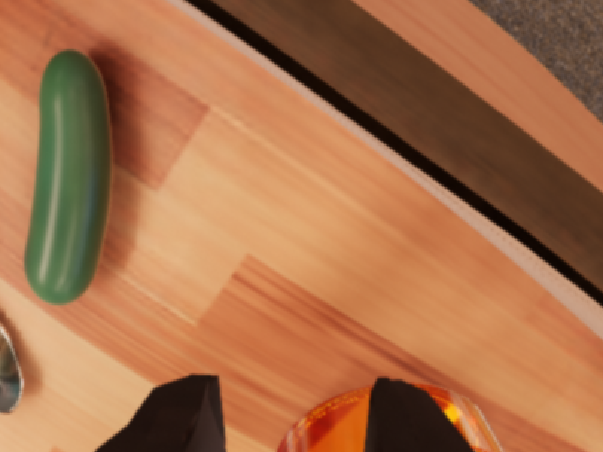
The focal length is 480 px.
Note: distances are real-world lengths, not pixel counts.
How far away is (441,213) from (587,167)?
0.165 ft

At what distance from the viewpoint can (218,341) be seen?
145mm

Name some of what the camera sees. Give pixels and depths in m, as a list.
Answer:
- green cucumber (69,106): 0.104 m

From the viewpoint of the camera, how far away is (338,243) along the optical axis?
135 mm

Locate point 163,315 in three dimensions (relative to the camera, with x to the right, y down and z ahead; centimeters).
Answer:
(-4.3, 2.8, 14.2)

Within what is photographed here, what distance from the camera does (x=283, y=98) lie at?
123 mm

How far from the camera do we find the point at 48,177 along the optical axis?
0.108 m

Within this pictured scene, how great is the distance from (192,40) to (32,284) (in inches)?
3.15

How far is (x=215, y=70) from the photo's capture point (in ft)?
0.396

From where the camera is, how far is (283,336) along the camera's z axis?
0.473 feet

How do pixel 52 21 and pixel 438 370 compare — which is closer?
pixel 52 21

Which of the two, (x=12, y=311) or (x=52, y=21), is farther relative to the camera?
(x=12, y=311)

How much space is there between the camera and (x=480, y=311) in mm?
142

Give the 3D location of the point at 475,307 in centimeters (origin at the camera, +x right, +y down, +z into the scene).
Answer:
(5.4, 2.6, 14.1)

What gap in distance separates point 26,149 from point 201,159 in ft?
0.186

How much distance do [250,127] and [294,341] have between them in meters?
0.066

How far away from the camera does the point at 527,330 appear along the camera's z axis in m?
0.144
